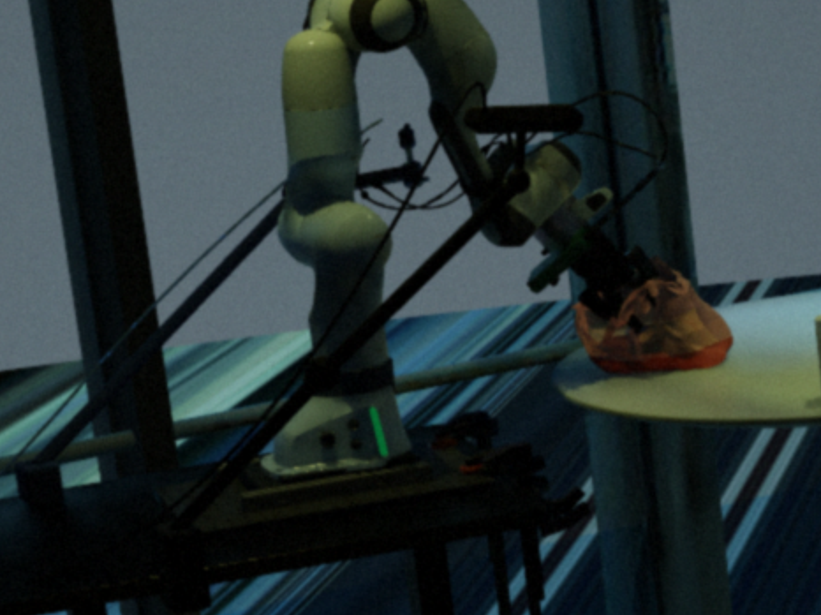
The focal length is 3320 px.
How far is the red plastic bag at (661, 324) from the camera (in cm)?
514.1
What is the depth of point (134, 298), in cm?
565.9
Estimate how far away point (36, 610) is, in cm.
455.4
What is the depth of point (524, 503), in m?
4.747
